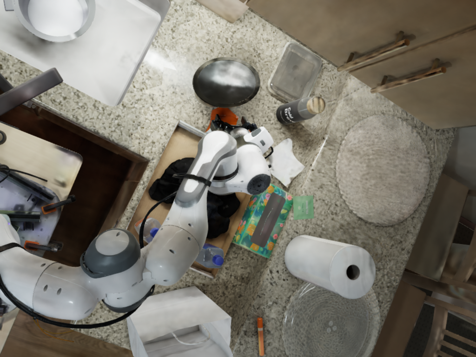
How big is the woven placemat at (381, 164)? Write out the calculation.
Actual size ≈ 39.1 cm
Edges: (377, 114), (388, 225)
Size in the image = √((388 - 377)² + (225 - 114)²) = 112 px
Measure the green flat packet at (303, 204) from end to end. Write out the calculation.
Actual size ≈ 7.5 cm
Edges: (303, 196), (304, 218)
Size in the image = √((304 - 303)² + (218 - 196)²) = 22 px
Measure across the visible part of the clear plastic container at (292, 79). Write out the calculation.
Actual size ≈ 18.0 cm
Edges: (284, 97), (306, 50)
Size in the image = √((306 - 284)² + (97 - 50)²) = 52 px
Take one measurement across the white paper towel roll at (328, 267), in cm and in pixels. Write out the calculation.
Actual size ≈ 14.2 cm
Edges: (320, 287), (339, 242)
Size in the image = √((339 - 320)² + (287 - 242)²) = 49 px
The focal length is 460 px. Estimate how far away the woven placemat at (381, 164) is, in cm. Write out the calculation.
Depth = focal length · actual size / size in the image = 460 · 39.1 / 112 = 160.6 cm
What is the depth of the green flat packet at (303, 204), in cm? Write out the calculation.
Depth = focal length · actual size / size in the image = 460 · 7.5 / 22 = 156.8 cm
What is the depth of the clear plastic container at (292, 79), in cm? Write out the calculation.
Depth = focal length · actual size / size in the image = 460 · 18.0 / 52 = 159.2 cm
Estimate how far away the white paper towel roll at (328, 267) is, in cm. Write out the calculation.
Depth = focal length · actual size / size in the image = 460 · 14.2 / 49 = 133.3 cm
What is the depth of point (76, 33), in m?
1.41
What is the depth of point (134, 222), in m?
1.42
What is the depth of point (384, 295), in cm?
160.9
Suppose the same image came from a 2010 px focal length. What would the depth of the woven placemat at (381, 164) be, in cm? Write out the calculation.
Depth = focal length · actual size / size in the image = 2010 · 39.1 / 112 = 701.7 cm
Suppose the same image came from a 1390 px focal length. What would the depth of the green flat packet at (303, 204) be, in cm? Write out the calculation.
Depth = focal length · actual size / size in the image = 1390 · 7.5 / 22 = 473.9 cm
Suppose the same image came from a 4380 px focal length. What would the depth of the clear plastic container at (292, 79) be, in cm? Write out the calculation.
Depth = focal length · actual size / size in the image = 4380 · 18.0 / 52 = 1516.2 cm
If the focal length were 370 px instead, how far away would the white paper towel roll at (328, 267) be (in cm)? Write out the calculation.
Depth = focal length · actual size / size in the image = 370 · 14.2 / 49 = 107.2 cm
